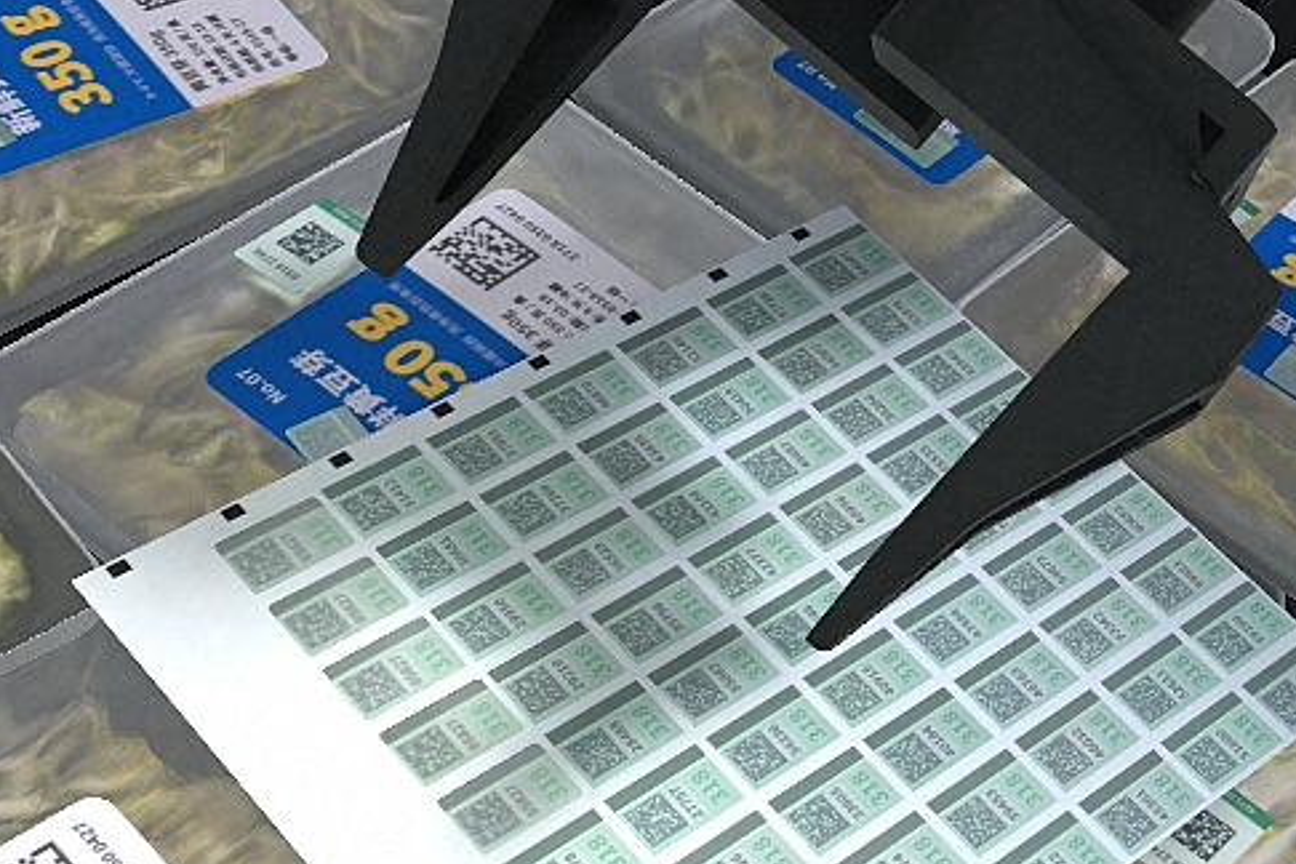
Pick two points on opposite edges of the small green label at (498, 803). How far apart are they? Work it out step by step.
Actual span ~ 2.5 cm
Opposite edges: (459, 828), (559, 766)
Span in the image = sqrt((559 - 459)**2 + (828 - 766)**2) = 118 px
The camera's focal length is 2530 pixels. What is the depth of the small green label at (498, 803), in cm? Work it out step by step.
Depth = focal length * actual span / span in the image = 2530 * 2.5 / 118 = 53.6 cm
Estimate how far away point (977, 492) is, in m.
0.373
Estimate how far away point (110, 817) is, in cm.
48.7
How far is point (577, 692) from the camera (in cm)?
52.3
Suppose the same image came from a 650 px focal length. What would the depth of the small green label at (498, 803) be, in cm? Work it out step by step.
Depth = focal length * actual span / span in the image = 650 * 2.5 / 118 = 13.8 cm
